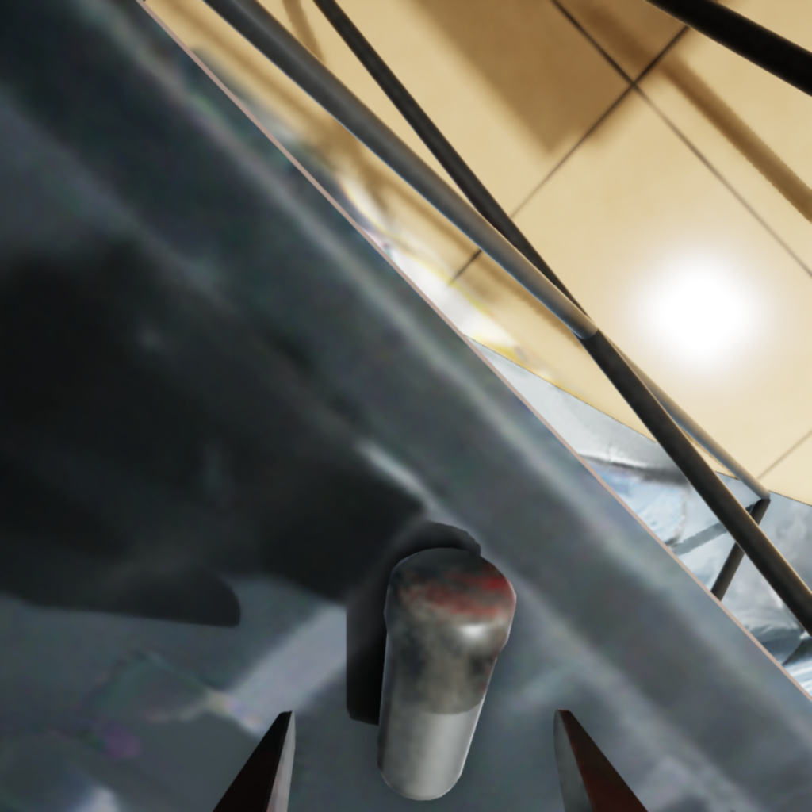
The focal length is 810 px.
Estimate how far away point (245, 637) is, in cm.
13.3
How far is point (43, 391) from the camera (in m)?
0.12
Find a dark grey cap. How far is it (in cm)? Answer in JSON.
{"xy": [451, 657], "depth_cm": 11.1}
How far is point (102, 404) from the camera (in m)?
0.12
